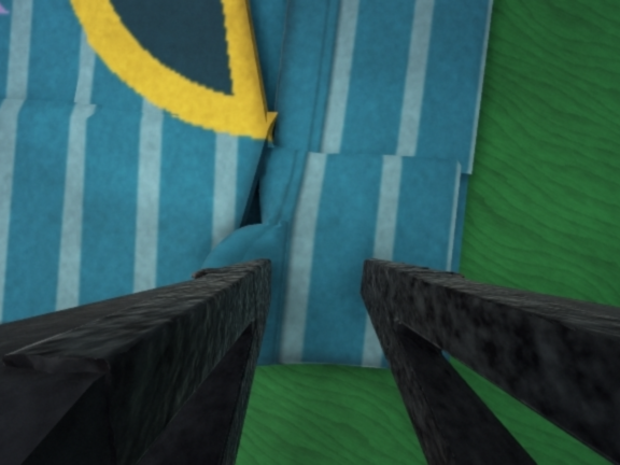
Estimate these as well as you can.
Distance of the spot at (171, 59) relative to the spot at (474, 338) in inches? 5
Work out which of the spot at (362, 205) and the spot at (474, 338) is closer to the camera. spot at (474, 338)
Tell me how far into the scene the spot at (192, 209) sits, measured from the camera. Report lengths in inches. 4
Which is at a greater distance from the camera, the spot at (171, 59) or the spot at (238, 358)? spot at (171, 59)
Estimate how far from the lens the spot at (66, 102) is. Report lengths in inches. 4
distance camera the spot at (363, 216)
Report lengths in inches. 4
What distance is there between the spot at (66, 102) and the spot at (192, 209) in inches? 2
